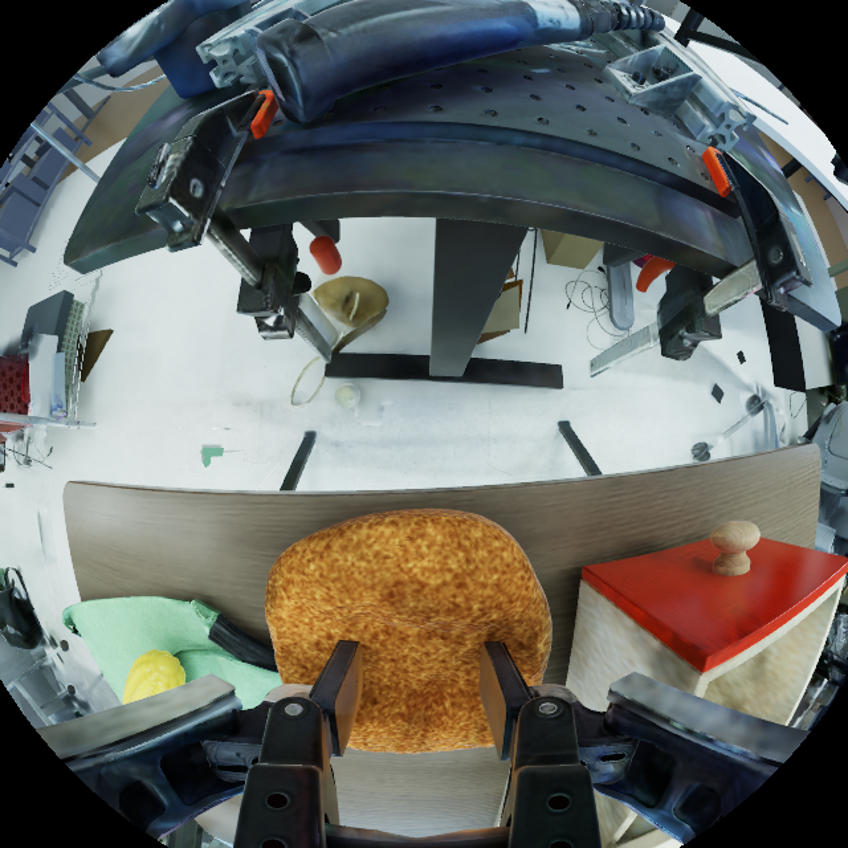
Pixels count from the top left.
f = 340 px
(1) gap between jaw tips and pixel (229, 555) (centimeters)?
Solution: roughly 11.4 cm
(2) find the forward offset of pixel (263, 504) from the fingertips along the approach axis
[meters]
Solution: roughly 0.050 m
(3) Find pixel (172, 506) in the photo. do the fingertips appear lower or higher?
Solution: lower
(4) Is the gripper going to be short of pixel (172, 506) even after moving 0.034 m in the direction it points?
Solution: yes
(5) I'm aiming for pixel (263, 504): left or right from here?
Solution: left
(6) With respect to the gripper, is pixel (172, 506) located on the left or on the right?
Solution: left
